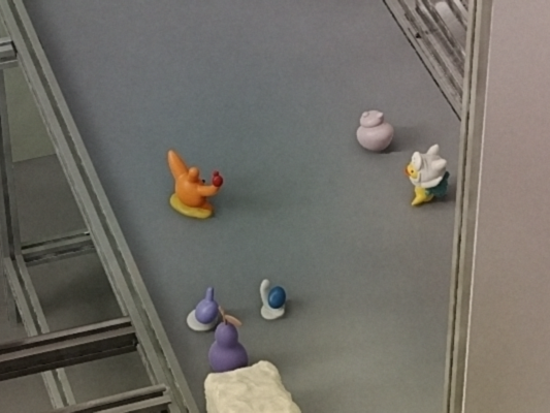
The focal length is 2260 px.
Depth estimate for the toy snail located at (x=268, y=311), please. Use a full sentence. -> In camera coordinates, the toy snail located at (x=268, y=311) has a depth of 2.54 m.
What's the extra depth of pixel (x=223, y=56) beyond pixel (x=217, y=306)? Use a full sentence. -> In this image, pixel (x=223, y=56) is behind pixel (x=217, y=306) by roughly 0.42 m.
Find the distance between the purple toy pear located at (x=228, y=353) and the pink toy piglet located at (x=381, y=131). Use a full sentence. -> The segment joining the purple toy pear located at (x=228, y=353) and the pink toy piglet located at (x=381, y=131) has a length of 0.44 m.
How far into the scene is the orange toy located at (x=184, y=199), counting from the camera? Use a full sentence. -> The orange toy located at (x=184, y=199) is at a depth of 2.67 m.
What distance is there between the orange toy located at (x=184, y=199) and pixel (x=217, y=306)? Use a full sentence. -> Measured in 3D, the distance from the orange toy located at (x=184, y=199) to pixel (x=217, y=306) is 0.20 m.
